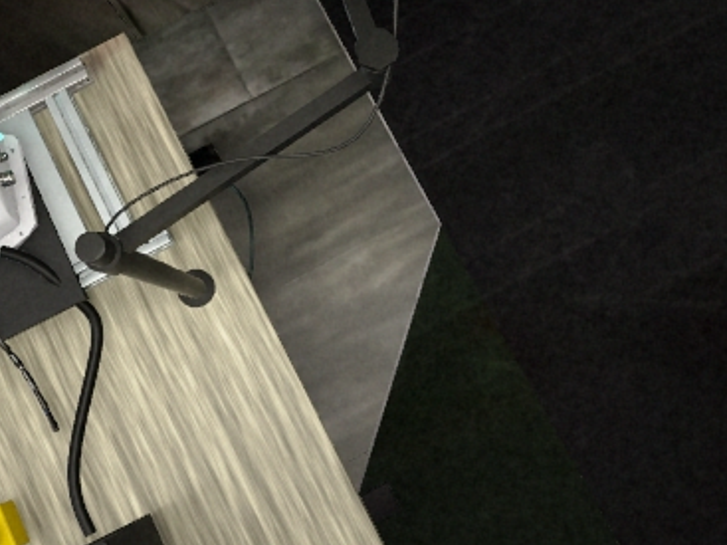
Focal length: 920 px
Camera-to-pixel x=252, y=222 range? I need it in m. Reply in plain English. Looks like 2.29 m.
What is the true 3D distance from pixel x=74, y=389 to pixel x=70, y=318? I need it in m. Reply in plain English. About 0.11 m.
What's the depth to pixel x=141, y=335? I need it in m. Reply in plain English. Close to 1.41 m.
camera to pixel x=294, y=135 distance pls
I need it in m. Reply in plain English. That's 0.95 m.
